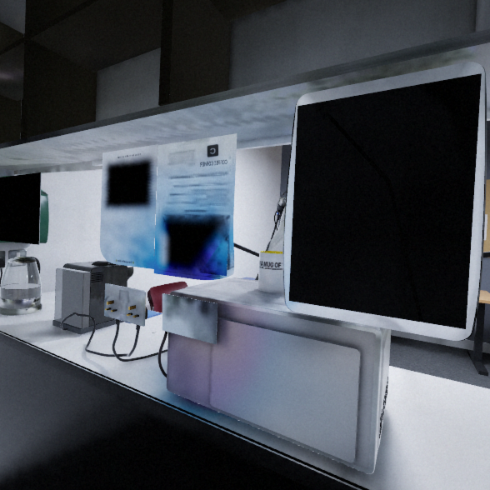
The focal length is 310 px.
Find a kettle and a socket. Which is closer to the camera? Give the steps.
Kettle: pixel (19, 292), depth ≈ 133.8 cm
Socket: pixel (186, 323), depth ≈ 67.5 cm
Compare the depths: 67.5 < 133.8
Closer to the camera: socket
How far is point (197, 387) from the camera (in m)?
0.683
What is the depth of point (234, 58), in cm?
91.4
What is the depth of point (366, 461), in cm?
50.0
